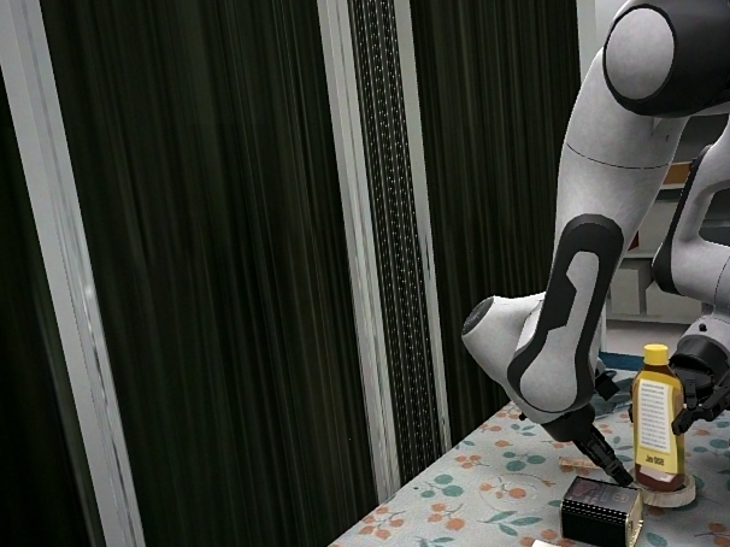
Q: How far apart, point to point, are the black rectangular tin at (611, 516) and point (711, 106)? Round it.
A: about 0.53 m
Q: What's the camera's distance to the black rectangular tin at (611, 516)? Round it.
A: about 0.75 m
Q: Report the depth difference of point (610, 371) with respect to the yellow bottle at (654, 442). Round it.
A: about 0.47 m
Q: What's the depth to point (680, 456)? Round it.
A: about 0.84 m
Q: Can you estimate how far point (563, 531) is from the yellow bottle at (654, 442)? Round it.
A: about 0.19 m
